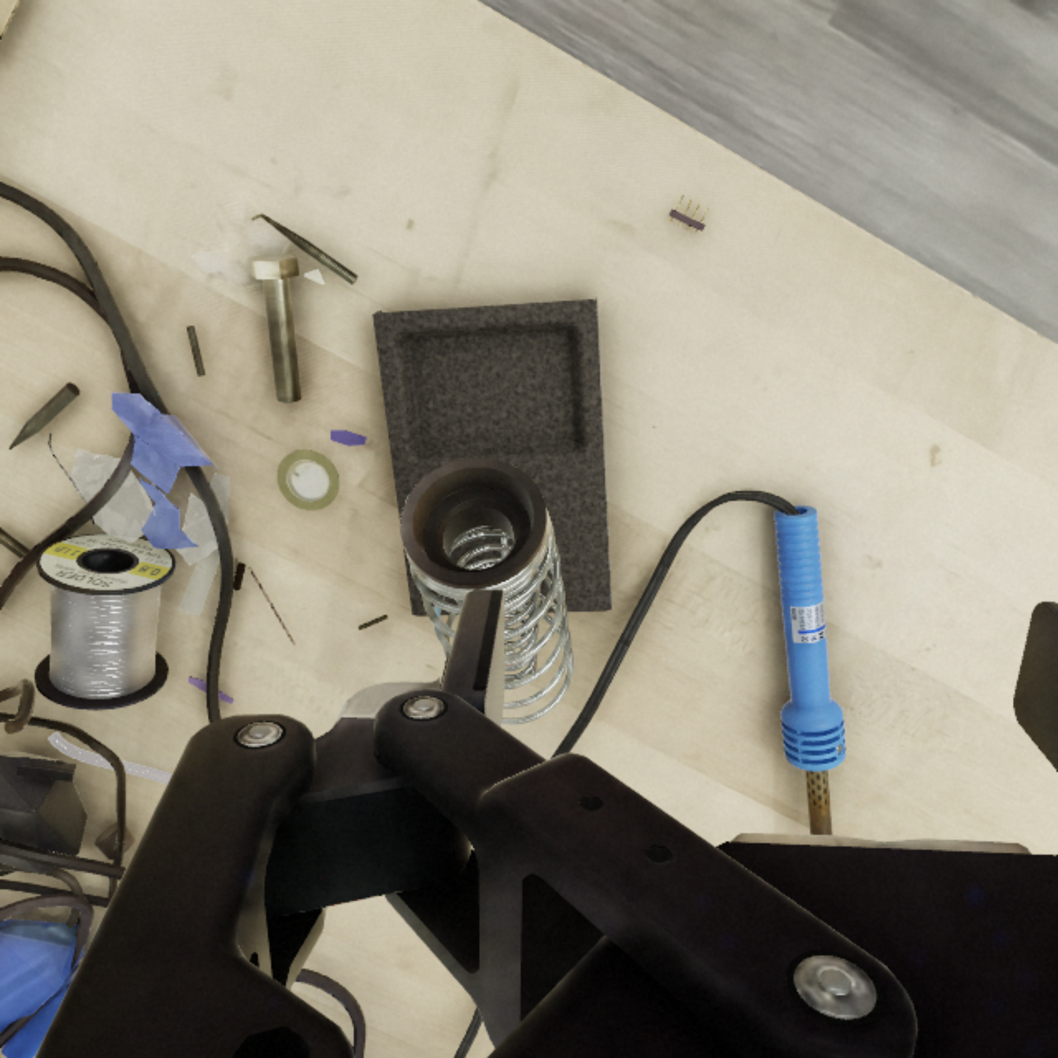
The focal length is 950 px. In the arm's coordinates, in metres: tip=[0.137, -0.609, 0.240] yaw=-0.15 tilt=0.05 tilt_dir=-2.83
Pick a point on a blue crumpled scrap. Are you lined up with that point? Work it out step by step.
Blue crumpled scrap: pixel (154, 440)
Going straight down, the gripper lands at: (679, 369)
Offset right in the picture ≈ -0.204 m
Offset up in the picture ≈ -0.030 m
Picture right, in the arm's axes = (cos(yaw), sin(yaw)) = (cos(-0.15), sin(-0.15)) = (0.989, -0.149)
Picture up, in the arm's axes = (-sin(yaw), cos(yaw)) = (0.149, 0.989)
Move = offset right · picture right + offset up · picture up = -0.204 · (0.989, -0.149) + (-0.030) · (0.149, 0.989) = (-0.206, 0.001) m
Goal = tip + move = (0.137, -0.609) + (-0.206, 0.001) = (-0.069, -0.608) m
Distance to move = √((-0.206)² + 0.001²) = 0.206 m
Lined up (within 0.02 m)? 0.206 ≥ 0.02, so no
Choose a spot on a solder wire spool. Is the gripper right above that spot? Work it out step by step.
Solder wire spool: pixel (93, 569)
Going straight down, the gripper lands at: (679, 369)
Offset right in the picture ≈ -0.238 m
Offset up in the picture ≈ -0.086 m
Picture right, in the arm's axes = (cos(yaw), sin(yaw)) = (cos(-0.15), sin(-0.15)) = (0.989, -0.149)
Picture up, in the arm's axes = (-sin(yaw), cos(yaw)) = (0.149, 0.989)
Move = offset right · picture right + offset up · picture up = -0.238 · (0.989, -0.149) + (-0.086) · (0.149, 0.989) = (-0.248, -0.050) m
Goal = tip + move = (0.137, -0.609) + (-0.248, -0.050) = (-0.111, -0.659) m
Distance to move = √((-0.248)² + (-0.050)²) = 0.253 m
Lined up (within 0.02 m)? 0.253 ≥ 0.02, so no
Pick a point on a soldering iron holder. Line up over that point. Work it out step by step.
Soldering iron holder: pixel (518, 521)
Going straight down, the gripper lands at: (679, 369)
Offset right in the picture ≈ -0.052 m
Offset up in the picture ≈ -0.026 m
Picture right, in the arm's axes = (cos(yaw), sin(yaw)) = (cos(-0.15), sin(-0.15)) = (0.989, -0.149)
Picture up, in the arm's axes = (-sin(yaw), cos(yaw)) = (0.149, 0.989)
Move = offset right · picture right + offset up · picture up = -0.052 · (0.989, -0.149) + (-0.026) · (0.149, 0.989) = (-0.055, -0.018) m
Goal = tip + move = (0.137, -0.609) + (-0.055, -0.018) = (0.082, -0.627) m
Distance to move = √((-0.055)² + (-0.018)²) = 0.058 m
Lined up before the move (within 0.02 m)? 0.058 ≥ 0.02, so no
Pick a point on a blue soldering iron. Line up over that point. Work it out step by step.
Blue soldering iron: pixel (809, 741)
Going straight down, the gripper lands at: (679, 369)
Offset right in the picture ≈ 0.063 m
Offset up in the picture ≈ -0.149 m
Picture right, in the arm's axes = (cos(yaw), sin(yaw)) = (cos(-0.15), sin(-0.15)) = (0.989, -0.149)
Picture up, in the arm's axes = (-sin(yaw), cos(yaw)) = (0.149, 0.989)
Move = offset right · picture right + offset up · picture up = 0.063 · (0.989, -0.149) + (-0.149) · (0.149, 0.989) = (0.040, -0.157) m
Goal = tip + move = (0.137, -0.609) + (0.040, -0.157) = (0.177, -0.766) m
Distance to move = √(0.040² + (-0.157)²) = 0.162 m
Lined up before the move (within 0.02 m)? 0.162 ≥ 0.02, so no
